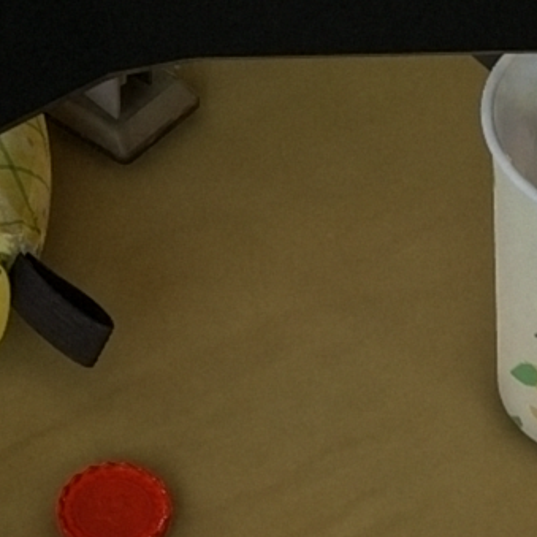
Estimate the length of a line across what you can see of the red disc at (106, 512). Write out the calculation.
Physical size ≈ 3.2 cm
Edge pixels: (57, 512), (171, 512)
Size in the image = 171 - 57 = 114 px
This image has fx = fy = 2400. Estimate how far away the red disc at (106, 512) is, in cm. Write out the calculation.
Depth = focal length · physical size / size in the image = 2400 · 3.2 / 114 = 67.4 cm
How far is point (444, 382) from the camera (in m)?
0.714
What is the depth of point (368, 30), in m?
0.268
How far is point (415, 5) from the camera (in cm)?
26.3
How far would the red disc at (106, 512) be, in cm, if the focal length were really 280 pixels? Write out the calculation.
Depth = focal length · physical size / size in the image = 280 · 3.2 / 114 = 7.9 cm
